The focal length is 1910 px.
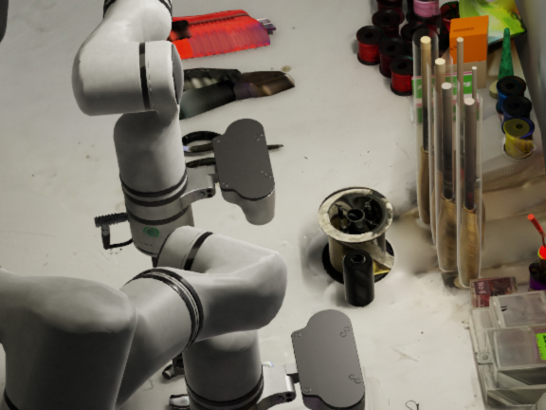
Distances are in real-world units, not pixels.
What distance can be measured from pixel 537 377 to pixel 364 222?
0.245 m

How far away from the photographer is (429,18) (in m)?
2.140

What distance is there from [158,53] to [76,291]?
0.453 metres

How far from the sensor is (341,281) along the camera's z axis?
75.69 inches

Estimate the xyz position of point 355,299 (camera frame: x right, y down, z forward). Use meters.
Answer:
(0.082, 0.093, 1.891)

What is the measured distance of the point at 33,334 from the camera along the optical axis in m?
1.115

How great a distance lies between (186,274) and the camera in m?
1.268

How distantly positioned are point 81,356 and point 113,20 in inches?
21.16

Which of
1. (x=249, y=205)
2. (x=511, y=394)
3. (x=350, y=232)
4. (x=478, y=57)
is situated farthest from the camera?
(x=478, y=57)

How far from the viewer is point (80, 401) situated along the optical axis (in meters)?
1.125

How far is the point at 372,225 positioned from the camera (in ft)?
6.203

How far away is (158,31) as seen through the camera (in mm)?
1612

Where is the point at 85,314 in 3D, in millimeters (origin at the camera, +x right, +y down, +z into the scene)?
(-109, 64, 1111)

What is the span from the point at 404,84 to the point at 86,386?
103.9 centimetres

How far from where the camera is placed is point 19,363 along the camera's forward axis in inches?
44.42

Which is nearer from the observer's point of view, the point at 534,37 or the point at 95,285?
the point at 95,285

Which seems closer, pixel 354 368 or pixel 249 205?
pixel 354 368
